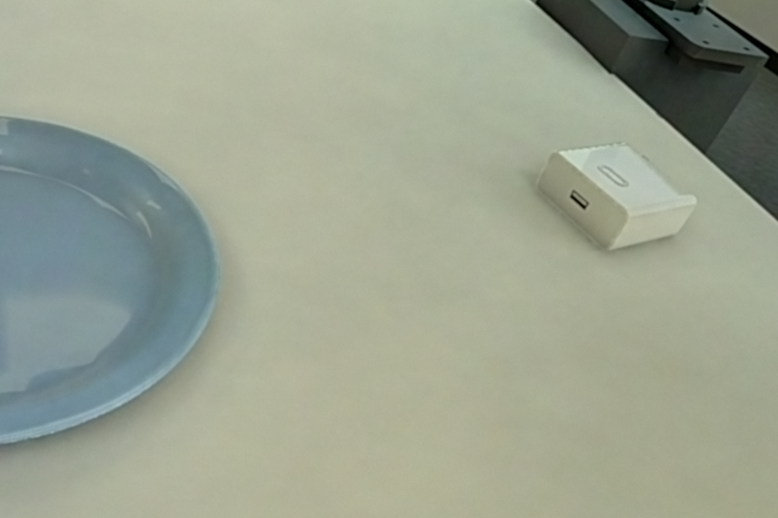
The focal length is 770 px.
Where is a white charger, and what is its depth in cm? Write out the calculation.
Pixel: (597, 187)
Opposite edges: (558, 151), (664, 236)
Apparent span = sqrt((664 - 558)^2 + (236 - 151)^2) = 136 px
Physical span: about 7.6 cm
Distance from the camera = focal length * physical span / apparent span = 770 * 7.6 / 136 = 43.0 cm
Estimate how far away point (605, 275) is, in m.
0.395
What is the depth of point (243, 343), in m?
0.300
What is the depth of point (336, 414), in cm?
28.3
